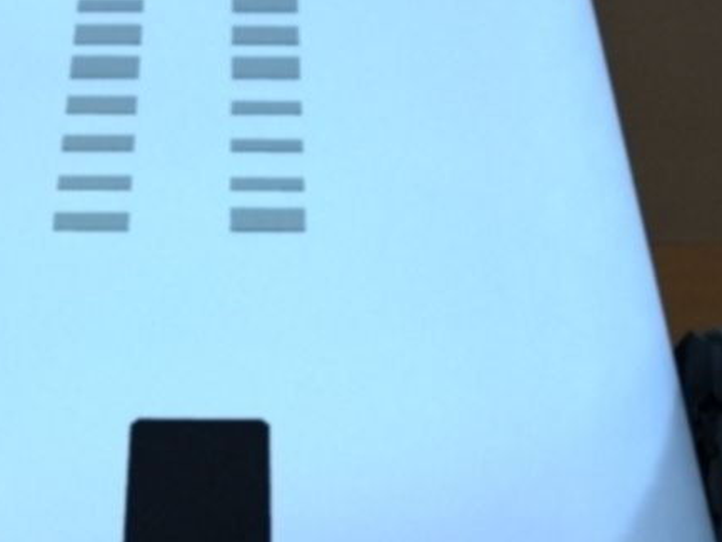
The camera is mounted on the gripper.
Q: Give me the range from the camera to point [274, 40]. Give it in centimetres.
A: 7.9
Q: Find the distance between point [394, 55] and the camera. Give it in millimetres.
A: 78
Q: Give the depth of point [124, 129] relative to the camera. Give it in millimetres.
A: 74
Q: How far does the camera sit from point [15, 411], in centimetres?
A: 6.3
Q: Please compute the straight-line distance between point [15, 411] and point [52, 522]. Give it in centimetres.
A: 0.5
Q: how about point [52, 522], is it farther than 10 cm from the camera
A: no
